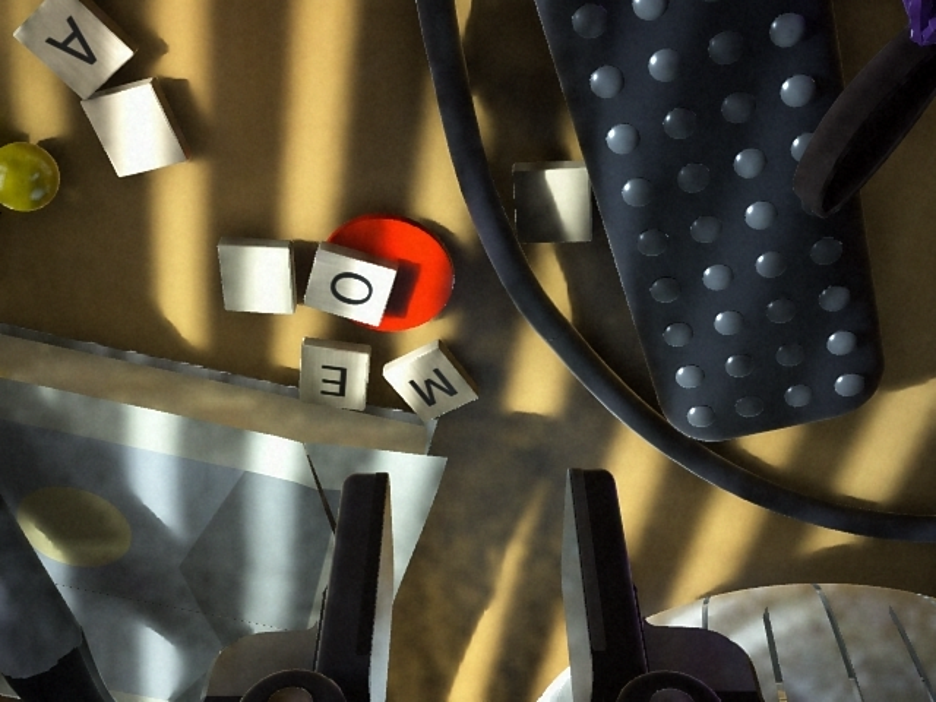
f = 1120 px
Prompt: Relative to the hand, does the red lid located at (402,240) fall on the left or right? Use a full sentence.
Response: Relative to the end effector, the red lid located at (402,240) falls on the left.

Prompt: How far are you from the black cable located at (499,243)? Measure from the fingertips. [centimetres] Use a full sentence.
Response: The gap between the jaw tips and the black cable located at (499,243) is about 10.9 centimetres.

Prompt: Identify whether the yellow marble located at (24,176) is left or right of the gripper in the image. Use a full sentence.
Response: To reach the yellow marble located at (24,176), the hand has to go left.

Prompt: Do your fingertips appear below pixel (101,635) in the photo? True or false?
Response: False.

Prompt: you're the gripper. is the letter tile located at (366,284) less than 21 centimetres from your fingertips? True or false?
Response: true

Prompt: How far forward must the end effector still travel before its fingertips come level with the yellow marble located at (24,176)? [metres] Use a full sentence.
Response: The remaining forward travel before the fingers are even with the yellow marble located at (24,176) is 0.113 metres.

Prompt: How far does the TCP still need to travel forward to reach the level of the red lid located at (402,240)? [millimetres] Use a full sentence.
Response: Along the gripper's pointing direction, the red lid located at (402,240) lies ahead of the fingertips by 121 millimetres.

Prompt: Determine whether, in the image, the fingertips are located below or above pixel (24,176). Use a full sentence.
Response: The fingertips appear below pixel (24,176) in the image.

